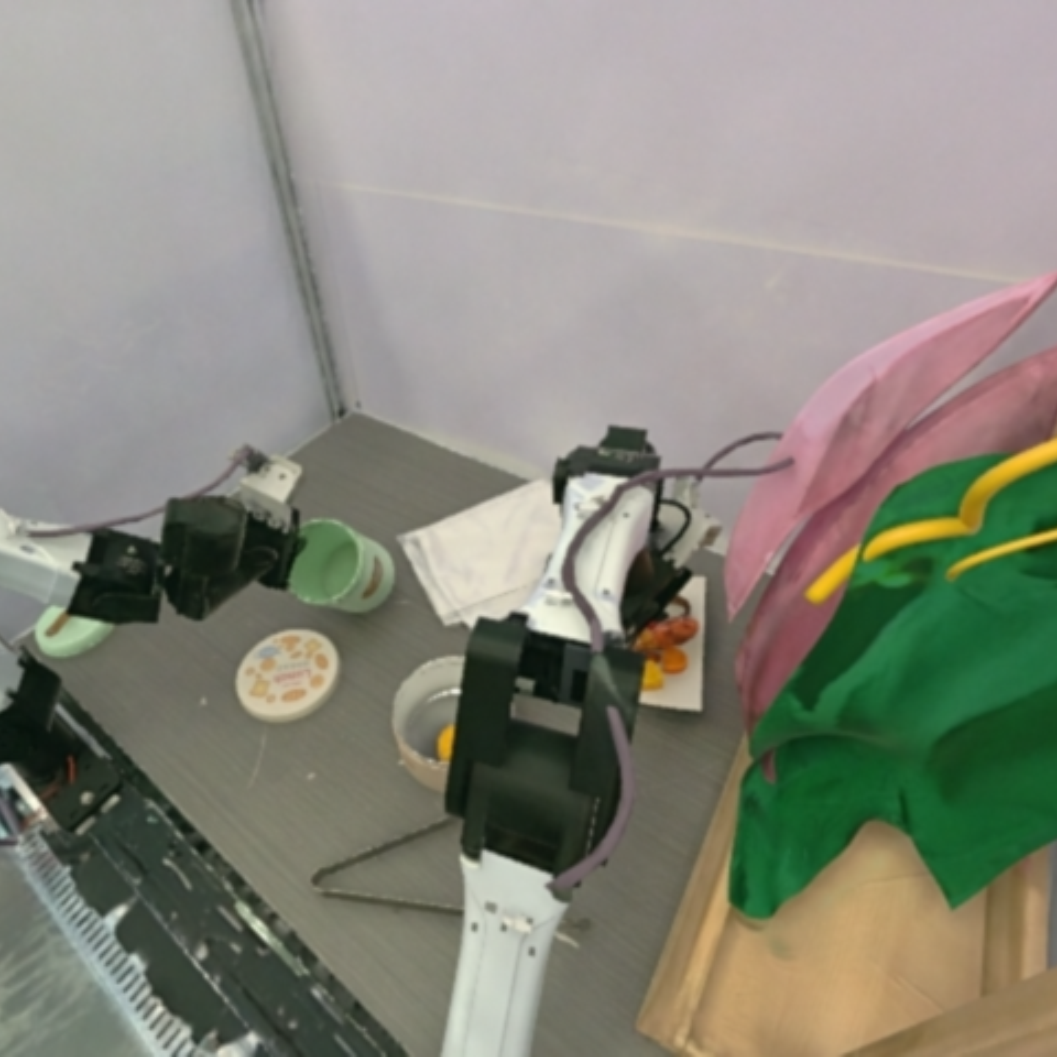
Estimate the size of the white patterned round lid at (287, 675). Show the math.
Physical size ≈ 13.4 cm
Opposite edges: (240, 699), (336, 651)
Apparent size = √((336 − 240)² + (699 − 651)²) = 107 px
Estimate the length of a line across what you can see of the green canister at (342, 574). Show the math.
Physical size ≈ 9.6 cm
Opposite edges: (335, 607), (352, 530)
Apparent size = √((352 − 335)² + (607 − 530)²) = 79 px
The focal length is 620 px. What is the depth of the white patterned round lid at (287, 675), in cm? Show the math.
Distance from the camera = focal length × physical size / apparent size = 620 × 13.4 / 107 = 77.6 cm
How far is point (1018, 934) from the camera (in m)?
0.528
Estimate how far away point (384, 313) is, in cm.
111.4
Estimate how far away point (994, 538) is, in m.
0.367
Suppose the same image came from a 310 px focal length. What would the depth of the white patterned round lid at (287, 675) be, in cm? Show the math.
Distance from the camera = focal length × physical size / apparent size = 310 × 13.4 / 107 = 38.8 cm
